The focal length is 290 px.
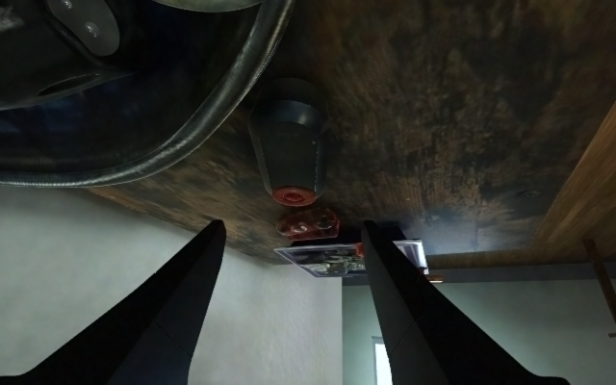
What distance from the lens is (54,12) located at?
0.063 metres

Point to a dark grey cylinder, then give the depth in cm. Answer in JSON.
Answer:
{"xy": [285, 106], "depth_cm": 11.8}

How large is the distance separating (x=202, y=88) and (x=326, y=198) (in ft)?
0.524

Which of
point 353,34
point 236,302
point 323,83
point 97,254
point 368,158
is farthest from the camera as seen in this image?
point 236,302

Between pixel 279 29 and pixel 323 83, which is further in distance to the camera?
pixel 323 83

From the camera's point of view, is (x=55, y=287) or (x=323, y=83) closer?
(x=323, y=83)

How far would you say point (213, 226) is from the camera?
120 mm

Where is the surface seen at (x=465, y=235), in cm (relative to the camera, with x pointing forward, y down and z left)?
(30.2, 4.5, -16.7)

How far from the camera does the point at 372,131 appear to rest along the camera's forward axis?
0.160 m

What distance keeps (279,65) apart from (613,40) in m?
0.128

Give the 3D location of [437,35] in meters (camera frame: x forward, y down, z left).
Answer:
(0.109, -0.060, -0.049)

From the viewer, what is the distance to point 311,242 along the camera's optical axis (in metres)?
0.309

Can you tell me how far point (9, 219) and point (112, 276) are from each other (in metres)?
0.086

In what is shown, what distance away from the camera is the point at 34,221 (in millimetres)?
214

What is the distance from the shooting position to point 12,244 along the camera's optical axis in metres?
0.201

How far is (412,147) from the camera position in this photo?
17.2cm

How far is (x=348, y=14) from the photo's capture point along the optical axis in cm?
10.4

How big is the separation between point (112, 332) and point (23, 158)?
0.110 m
